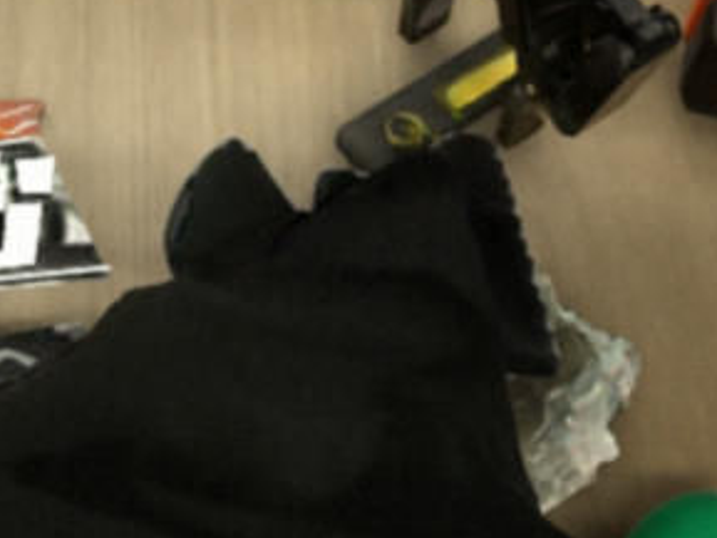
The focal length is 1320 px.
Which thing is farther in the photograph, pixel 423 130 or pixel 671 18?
pixel 423 130

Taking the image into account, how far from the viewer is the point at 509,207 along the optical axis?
43.2cm

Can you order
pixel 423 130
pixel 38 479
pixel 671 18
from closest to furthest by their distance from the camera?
pixel 38 479 → pixel 671 18 → pixel 423 130

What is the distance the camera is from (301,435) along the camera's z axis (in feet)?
1.01

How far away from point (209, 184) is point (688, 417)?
0.19 metres

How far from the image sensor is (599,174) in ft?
1.70

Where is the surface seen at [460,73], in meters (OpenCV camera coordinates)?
(0.040, -0.077, 0.522)

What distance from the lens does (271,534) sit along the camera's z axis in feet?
0.92

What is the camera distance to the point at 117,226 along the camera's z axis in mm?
487

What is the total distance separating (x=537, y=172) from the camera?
51.5 cm

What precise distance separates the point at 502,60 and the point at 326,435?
25.3 cm

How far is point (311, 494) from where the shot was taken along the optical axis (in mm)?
292

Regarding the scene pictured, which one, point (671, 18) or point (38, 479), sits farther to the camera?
point (671, 18)

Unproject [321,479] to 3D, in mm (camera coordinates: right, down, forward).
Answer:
(-8, 47, 296)

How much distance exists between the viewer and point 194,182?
41.0cm

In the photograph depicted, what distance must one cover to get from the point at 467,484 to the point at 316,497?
0.125ft

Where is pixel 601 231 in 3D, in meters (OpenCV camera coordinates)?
(0.093, -0.014, 0.505)

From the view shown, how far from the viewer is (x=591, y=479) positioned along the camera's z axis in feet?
1.46

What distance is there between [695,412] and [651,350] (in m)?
0.03

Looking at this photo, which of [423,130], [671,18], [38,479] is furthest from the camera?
[423,130]

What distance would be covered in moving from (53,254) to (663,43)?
204 mm
